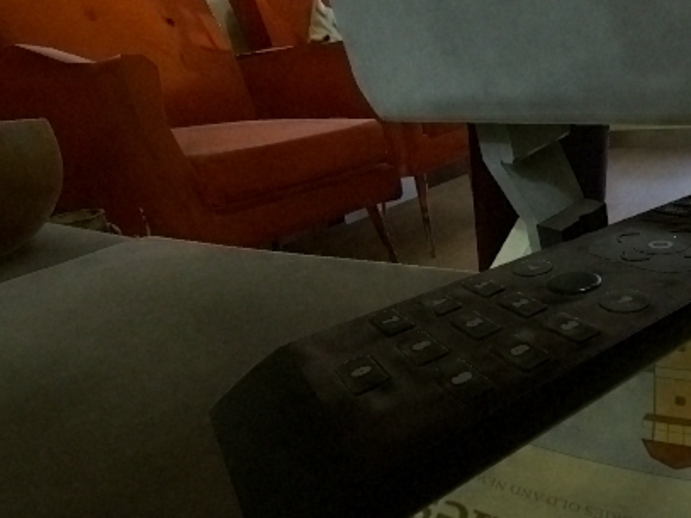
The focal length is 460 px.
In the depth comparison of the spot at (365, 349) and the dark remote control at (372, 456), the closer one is the dark remote control at (372, 456).
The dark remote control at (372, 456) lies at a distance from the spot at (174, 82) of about sixty-three inches.
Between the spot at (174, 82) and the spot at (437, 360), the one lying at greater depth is the spot at (174, 82).
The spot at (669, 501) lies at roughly three inches from the camera.
